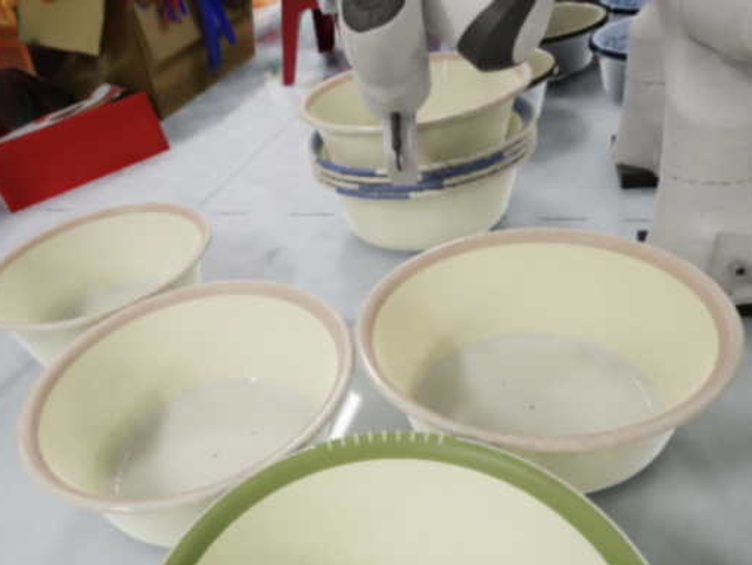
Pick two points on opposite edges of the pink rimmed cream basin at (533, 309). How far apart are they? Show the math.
Physical size ≈ 35.1 cm
Edge pixels: (380, 281), (712, 405)
Size in the image = √((712 − 380)² + (405 − 281)²) = 354 px
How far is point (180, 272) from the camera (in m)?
0.904
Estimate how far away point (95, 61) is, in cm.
196.1
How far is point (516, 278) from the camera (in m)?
0.830
